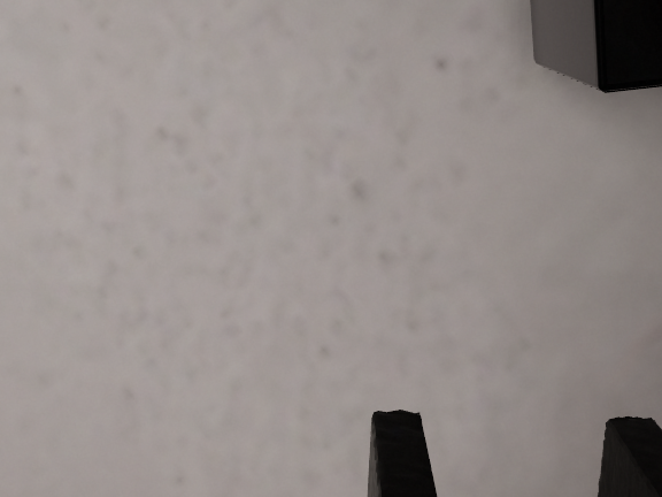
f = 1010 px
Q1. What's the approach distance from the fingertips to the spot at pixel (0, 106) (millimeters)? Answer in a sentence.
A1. The approach-axis offset between the TCP and the spot at pixel (0, 106) is 107mm.

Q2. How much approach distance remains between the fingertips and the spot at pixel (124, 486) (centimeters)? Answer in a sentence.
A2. The gripper's remaining advance to be level with the spot at pixel (124, 486) is 10.6cm.

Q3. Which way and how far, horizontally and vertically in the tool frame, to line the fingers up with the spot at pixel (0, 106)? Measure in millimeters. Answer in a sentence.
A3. The alignment correction needed for the spot at pixel (0, 106) in the gripper's frame is 117mm left and 50mm up.

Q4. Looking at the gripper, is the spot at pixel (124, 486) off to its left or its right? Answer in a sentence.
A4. From the hand's current position, the spot at pixel (124, 486) is to the left.

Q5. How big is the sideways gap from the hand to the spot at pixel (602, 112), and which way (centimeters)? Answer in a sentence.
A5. Compared with the fingertips, the spot at pixel (602, 112) sits off to the side by 3.7cm right.

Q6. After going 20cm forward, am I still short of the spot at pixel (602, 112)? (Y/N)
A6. N

